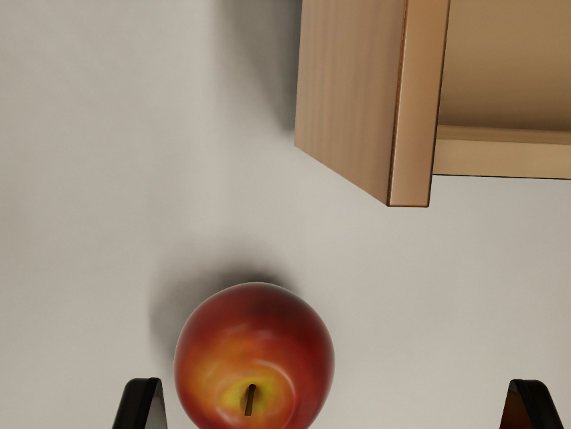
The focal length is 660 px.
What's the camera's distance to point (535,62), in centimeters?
30.6
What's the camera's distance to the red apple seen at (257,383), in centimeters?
32.0
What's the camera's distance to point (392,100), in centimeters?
19.9
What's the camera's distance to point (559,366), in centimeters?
42.3
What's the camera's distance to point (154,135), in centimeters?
35.0
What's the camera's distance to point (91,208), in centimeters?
35.4
